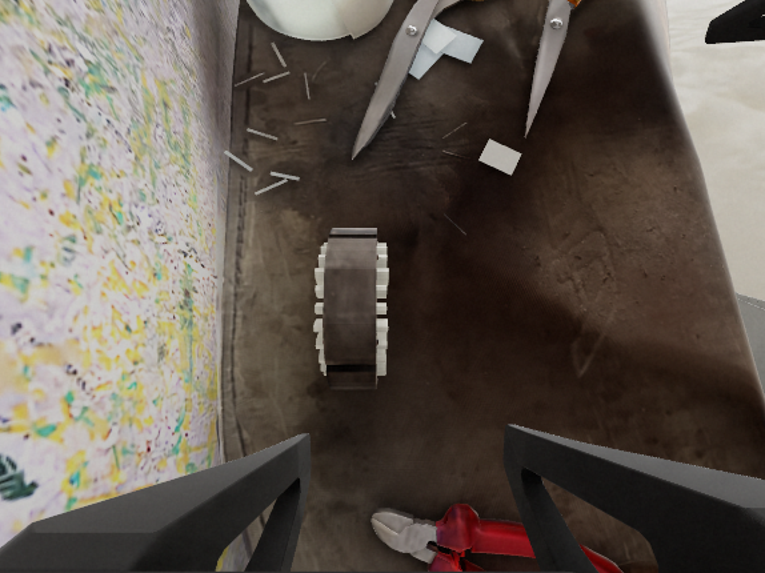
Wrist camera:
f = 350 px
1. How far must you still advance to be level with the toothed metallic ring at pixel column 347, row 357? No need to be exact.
~7 cm
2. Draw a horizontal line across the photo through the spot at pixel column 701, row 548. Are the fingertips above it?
yes
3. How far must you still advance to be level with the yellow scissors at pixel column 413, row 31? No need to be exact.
~23 cm
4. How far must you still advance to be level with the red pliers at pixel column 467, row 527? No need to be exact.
~10 cm
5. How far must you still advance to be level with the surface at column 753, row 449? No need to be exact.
~13 cm
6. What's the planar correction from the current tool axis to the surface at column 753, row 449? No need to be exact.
right: 27 cm, then down: 8 cm
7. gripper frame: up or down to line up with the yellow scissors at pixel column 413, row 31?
up
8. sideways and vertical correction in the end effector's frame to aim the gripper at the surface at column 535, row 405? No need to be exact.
right: 11 cm, then down: 5 cm
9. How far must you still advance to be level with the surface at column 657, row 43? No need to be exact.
~25 cm
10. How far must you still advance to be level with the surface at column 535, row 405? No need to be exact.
~14 cm
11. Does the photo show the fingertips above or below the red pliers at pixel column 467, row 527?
above
